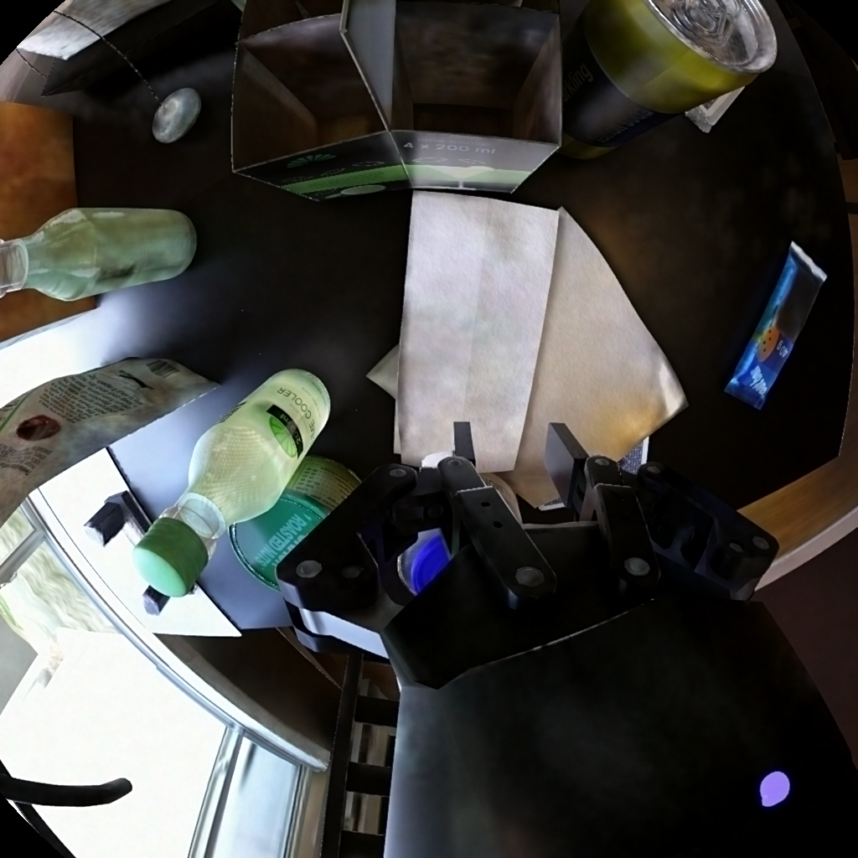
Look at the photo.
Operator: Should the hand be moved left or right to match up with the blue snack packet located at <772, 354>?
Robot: right
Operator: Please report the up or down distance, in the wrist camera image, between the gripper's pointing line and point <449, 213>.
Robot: up 10.7 cm
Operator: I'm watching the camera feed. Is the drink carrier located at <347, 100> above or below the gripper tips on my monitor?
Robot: above
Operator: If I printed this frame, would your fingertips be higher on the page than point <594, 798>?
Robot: yes
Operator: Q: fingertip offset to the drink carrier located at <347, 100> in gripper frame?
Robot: left 8.0 cm / up 17.3 cm / forward 4.9 cm
